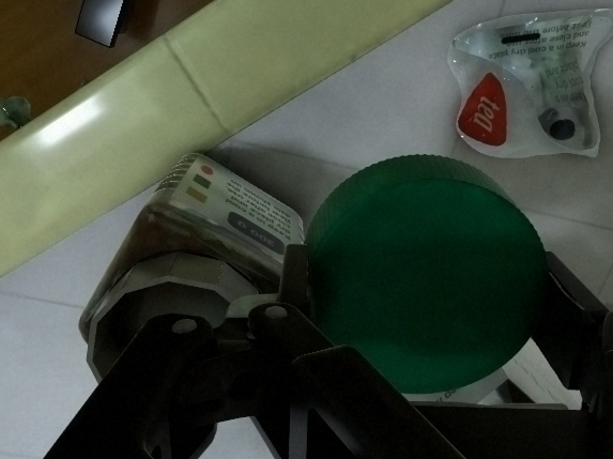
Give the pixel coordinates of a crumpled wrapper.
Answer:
[536,41]

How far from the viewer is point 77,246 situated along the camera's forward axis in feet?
1.010

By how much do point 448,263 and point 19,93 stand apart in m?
1.218

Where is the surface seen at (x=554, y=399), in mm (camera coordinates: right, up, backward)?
(102, -70, -232)

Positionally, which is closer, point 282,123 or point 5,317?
point 282,123

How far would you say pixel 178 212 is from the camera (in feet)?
0.691

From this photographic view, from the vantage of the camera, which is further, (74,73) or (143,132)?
(74,73)

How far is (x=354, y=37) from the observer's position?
0.885ft

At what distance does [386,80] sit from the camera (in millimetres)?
280

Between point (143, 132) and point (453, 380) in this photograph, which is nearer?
point (453, 380)

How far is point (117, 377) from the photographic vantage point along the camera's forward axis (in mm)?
99

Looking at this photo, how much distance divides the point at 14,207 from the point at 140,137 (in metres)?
0.074

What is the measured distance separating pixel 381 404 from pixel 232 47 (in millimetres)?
219

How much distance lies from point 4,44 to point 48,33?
87 millimetres

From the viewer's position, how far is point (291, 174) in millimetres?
296

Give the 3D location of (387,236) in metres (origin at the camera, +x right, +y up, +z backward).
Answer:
(0.021, -0.002, -0.145)

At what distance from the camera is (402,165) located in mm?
152

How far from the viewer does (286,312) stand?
0.396 feet
